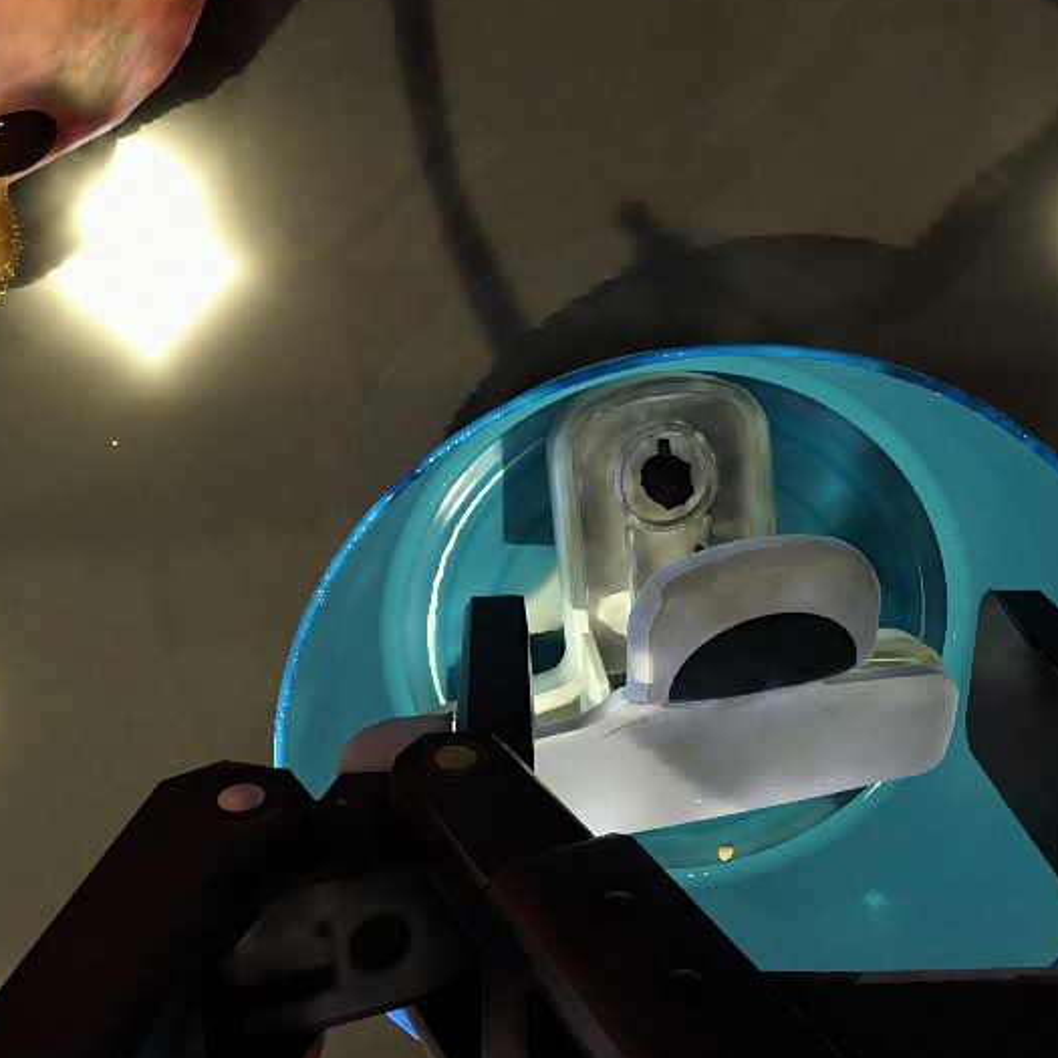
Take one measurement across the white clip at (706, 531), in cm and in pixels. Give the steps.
True span: about 7.0 cm
Opposite edges: (674, 371), (761, 807)
Span in pixels = sqrt((761 - 674)^2 + (807 - 371)^2) = 445 px
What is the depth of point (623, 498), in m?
0.197
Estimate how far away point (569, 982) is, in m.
0.086
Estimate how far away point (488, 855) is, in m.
0.104
